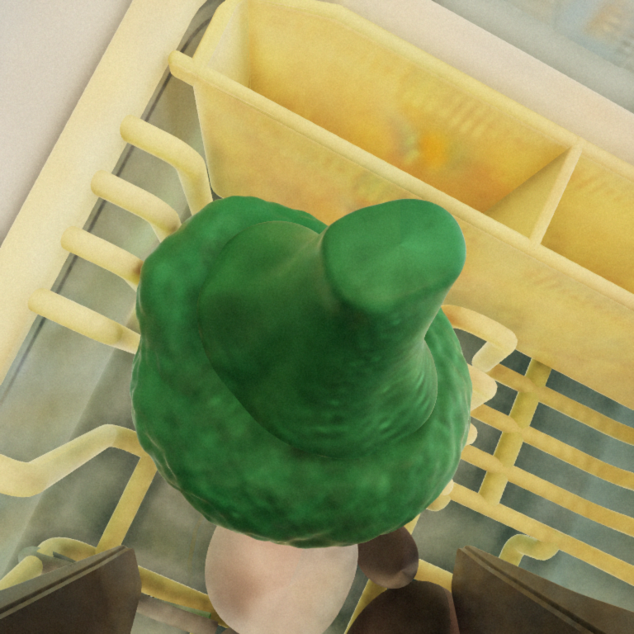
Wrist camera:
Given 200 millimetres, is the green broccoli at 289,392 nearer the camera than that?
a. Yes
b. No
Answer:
a
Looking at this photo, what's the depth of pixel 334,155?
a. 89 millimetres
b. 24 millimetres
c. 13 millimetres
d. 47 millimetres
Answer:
a
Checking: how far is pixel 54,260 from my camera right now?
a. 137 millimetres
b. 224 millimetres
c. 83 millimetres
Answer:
c
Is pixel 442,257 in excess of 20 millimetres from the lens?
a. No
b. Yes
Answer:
b
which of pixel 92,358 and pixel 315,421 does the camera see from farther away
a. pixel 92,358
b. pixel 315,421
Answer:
a
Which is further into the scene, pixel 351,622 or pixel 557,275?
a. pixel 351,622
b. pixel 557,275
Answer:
a
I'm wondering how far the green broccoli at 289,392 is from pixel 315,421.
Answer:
4 millimetres
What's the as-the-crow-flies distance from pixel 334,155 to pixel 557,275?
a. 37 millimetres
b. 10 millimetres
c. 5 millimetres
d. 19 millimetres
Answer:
a
